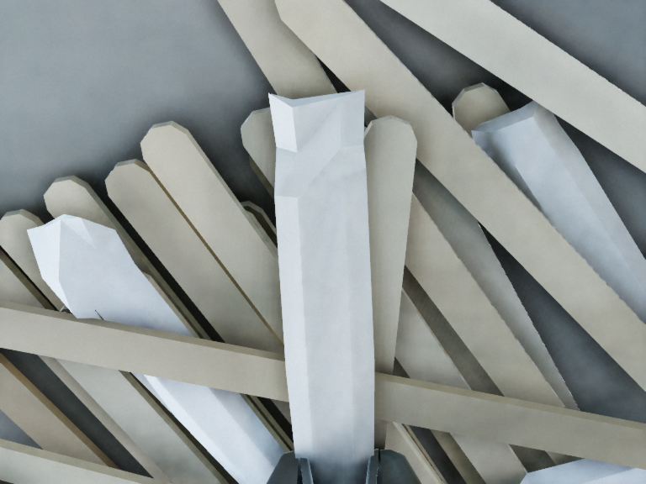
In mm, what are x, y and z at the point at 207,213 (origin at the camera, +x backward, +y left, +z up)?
(-86, 13, 3)

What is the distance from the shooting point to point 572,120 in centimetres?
8.1

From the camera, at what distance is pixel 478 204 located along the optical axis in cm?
8.5

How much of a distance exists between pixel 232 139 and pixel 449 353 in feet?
0.132

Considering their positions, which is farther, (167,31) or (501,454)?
(501,454)

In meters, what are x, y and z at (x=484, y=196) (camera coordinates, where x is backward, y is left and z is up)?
(-0.085, -0.018, 0.005)

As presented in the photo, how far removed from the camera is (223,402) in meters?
0.096

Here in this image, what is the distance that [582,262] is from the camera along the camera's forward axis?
8.9 cm

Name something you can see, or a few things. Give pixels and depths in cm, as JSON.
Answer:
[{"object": "wooden stir stick", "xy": [458, 174], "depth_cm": 8.4}, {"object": "wrapped stir stick", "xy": [117, 286], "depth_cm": 8.8}, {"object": "paper-wrapped stir stick", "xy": [328, 281], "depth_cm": 8.1}]

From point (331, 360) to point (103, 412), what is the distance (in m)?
0.039

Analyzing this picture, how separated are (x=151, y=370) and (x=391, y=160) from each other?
38 mm

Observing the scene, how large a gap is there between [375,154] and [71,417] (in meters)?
0.062

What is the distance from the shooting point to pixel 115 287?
8.8cm

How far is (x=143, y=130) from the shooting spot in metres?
0.088

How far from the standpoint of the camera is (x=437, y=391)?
0.089 m

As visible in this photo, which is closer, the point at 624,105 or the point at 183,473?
the point at 624,105

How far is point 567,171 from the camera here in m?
0.086
